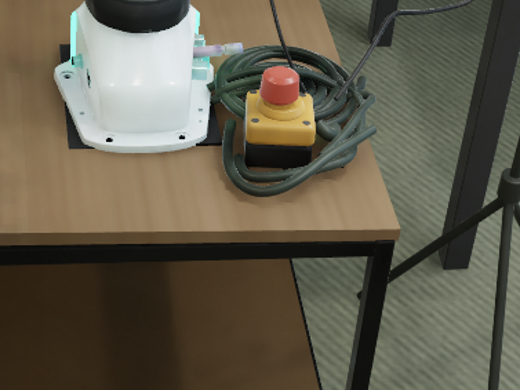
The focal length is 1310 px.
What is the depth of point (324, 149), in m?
1.44
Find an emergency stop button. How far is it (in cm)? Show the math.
Pixel: (283, 132)
Endpoints: (280, 66), (280, 167)
Size in the image = 167 - 66 = 101 px
Real size ≈ 11.3 cm
Depth = focal length · real size / size in the image = 1310 · 11.3 / 101 = 146.6 cm
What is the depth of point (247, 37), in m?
1.68
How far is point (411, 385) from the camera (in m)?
2.02
